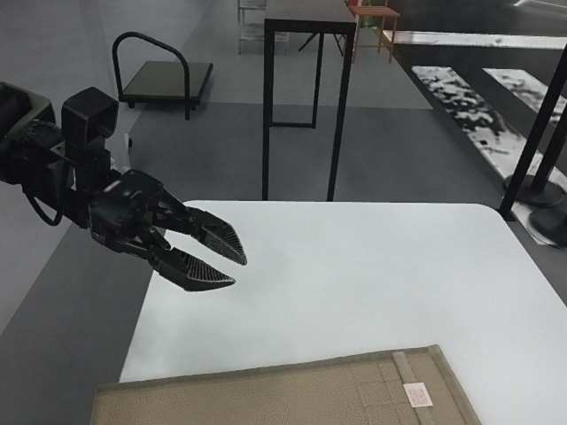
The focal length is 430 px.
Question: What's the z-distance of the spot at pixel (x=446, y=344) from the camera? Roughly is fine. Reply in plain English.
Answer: Roughly 0.55 m from the viewpoint.

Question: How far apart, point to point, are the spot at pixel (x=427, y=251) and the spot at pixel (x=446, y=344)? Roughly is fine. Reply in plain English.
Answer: 0.18 m

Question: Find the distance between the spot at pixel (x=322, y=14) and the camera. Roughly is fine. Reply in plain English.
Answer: Around 1.58 m.

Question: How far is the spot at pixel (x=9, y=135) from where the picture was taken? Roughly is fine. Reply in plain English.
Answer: I'd estimate 0.47 m.

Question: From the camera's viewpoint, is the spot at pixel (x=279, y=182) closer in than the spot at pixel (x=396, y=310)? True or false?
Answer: false

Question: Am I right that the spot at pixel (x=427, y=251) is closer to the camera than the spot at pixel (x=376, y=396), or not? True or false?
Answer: false

